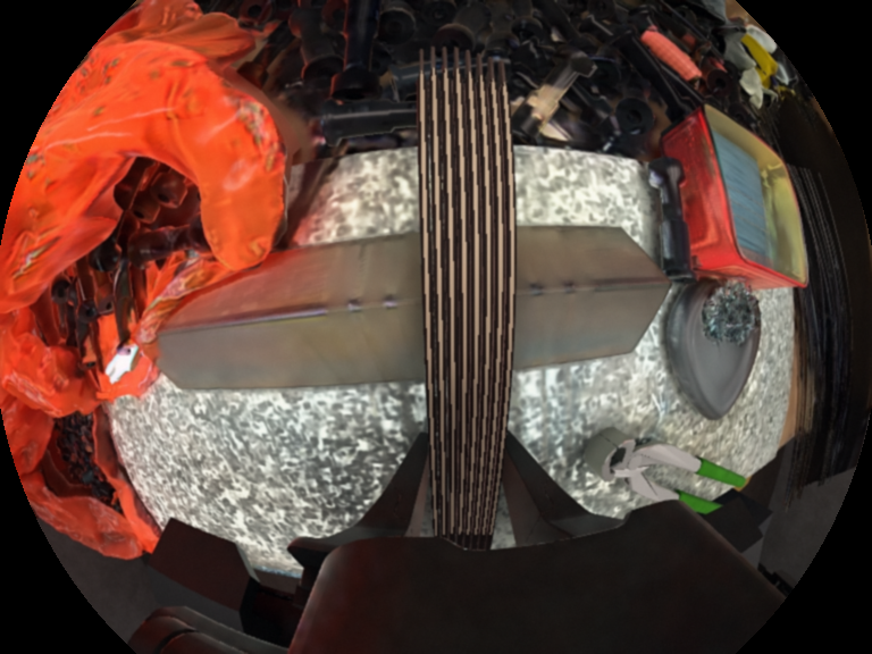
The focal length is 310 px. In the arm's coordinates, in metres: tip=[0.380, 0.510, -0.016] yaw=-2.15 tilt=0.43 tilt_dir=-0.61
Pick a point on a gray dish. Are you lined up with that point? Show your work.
Gray dish: pixel (715, 392)
Where the gripper would land: (457, 428)
Offset right in the image ≈ 0.167 m
Offset up in the image ≈ 0.009 m
Image right, in the arm's axes = (cos(yaw), sin(yaw)) = (cos(-2.15), sin(-2.15)) = (-0.547, -0.837)
Image up, in the arm's axes = (-sin(yaw), cos(yaw)) = (0.837, -0.547)
Move = offset right * image right + offset up * image up = 0.167 * (-0.547, -0.837) + 0.009 * (0.837, -0.547) = (-0.084, -0.145) m
Target = tip + move = (0.380, 0.510) + (-0.084, -0.145) = (0.296, 0.365) m
Distance to move = sqrt((-0.084)^2 + (-0.145)^2) = 0.168 m
Lined up (within 0.02 m)? 0.168 >= 0.02, so no
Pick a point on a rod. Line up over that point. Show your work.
Rod: pixel (483, 126)
Where the gripper would land: (457, 428)
Offset right in the image ≈ 0.004 m
Offset up in the image ≈ 0.118 m
Image right, in the arm's axes = (cos(yaw), sin(yaw)) = (cos(-2.15), sin(-2.15)) = (-0.547, -0.837)
Image up, in the arm's axes = (-sin(yaw), cos(yaw)) = (0.837, -0.547)
Move = offset right * image right + offset up * image up = 0.004 * (-0.547, -0.837) + 0.118 * (0.837, -0.547) = (0.097, -0.068) m
Target = tip + move = (0.380, 0.510) + (0.097, -0.068) = (0.477, 0.442) m
Distance to move = sqrt(0.097^2 + (-0.068)^2) = 0.118 m
Lined up already (within 0.02 m)? 0.118 >= 0.02, so no
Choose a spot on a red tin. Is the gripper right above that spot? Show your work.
Red tin: pixel (714, 228)
Where the gripper would land: (457, 428)
Offset right in the image ≈ 0.137 m
Offset up in the image ≈ 0.104 m
Image right, in the arm's axes = (cos(yaw), sin(yaw)) = (cos(-2.15), sin(-2.15)) = (-0.547, -0.837)
Image up, in the arm's axes = (-sin(yaw), cos(yaw)) = (0.837, -0.547)
Move = offset right * image right + offset up * image up = 0.137 * (-0.547, -0.837) + 0.104 * (0.837, -0.547) = (0.012, -0.172) m
Target = tip + move = (0.380, 0.510) + (0.012, -0.172) = (0.392, 0.338) m
Distance to move = sqrt(0.012^2 + (-0.172)^2) = 0.172 m
Lined up (within 0.02 m)? 0.172 >= 0.02, so no
